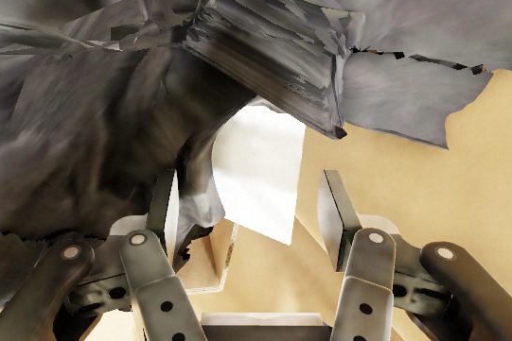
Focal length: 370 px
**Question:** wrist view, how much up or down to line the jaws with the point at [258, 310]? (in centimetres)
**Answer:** 14 centimetres down

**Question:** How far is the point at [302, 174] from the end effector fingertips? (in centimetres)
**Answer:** 5 centimetres

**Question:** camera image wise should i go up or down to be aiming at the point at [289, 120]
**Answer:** up

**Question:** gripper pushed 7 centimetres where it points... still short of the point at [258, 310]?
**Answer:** no

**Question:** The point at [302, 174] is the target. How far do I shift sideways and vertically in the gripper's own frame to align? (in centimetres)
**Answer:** 3 centimetres right and 2 centimetres down

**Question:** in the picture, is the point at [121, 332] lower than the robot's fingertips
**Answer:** yes

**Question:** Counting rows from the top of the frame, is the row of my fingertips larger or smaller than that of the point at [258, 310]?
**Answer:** smaller

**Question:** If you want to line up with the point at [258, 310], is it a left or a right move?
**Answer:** right

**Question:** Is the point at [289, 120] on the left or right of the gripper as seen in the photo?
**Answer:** right

